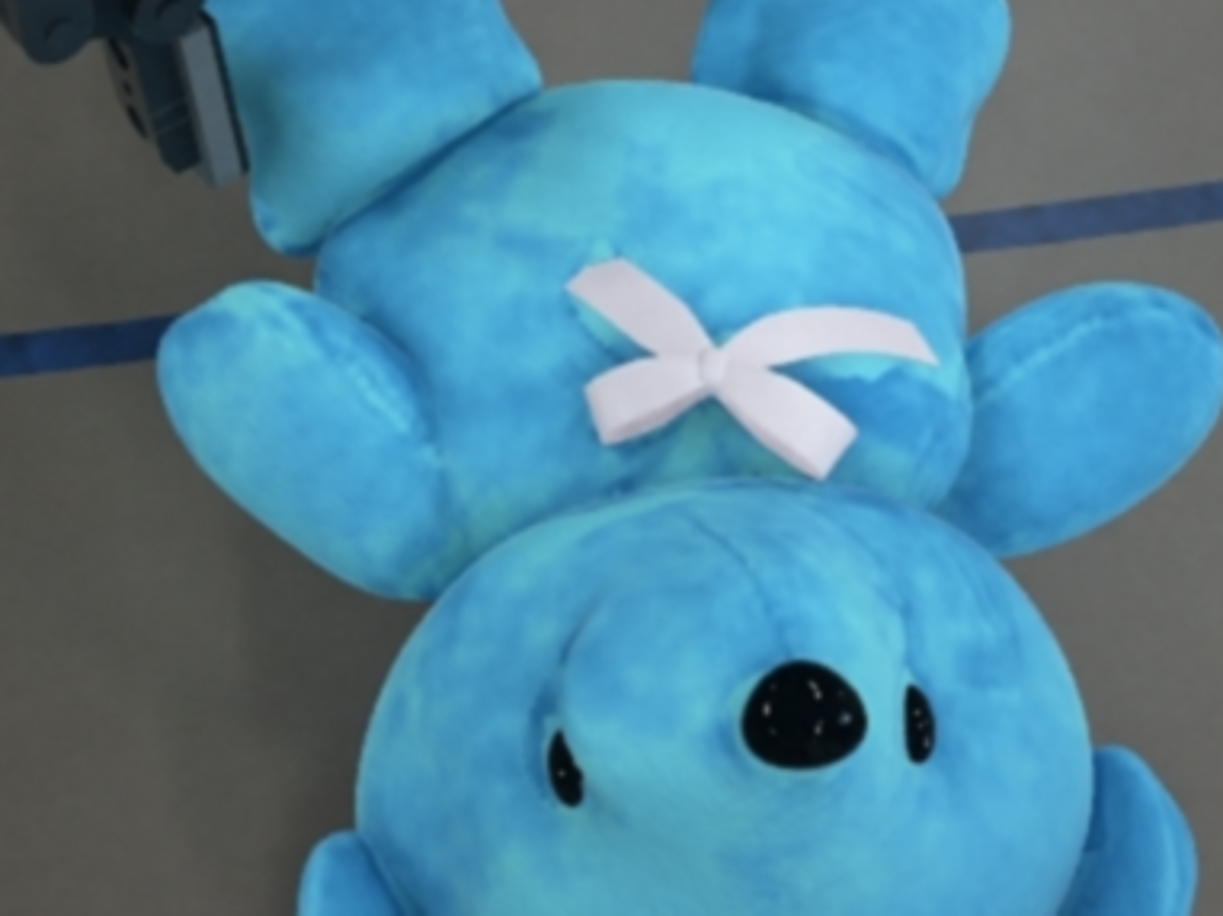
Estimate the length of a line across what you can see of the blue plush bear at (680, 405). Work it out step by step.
True span ≈ 17.3 cm
Edge pixels: (166, 405), (1222, 405)
Span in the image = 1222 - 166 = 1056 px
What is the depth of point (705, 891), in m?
0.324
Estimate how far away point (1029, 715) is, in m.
0.356
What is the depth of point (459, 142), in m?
0.403
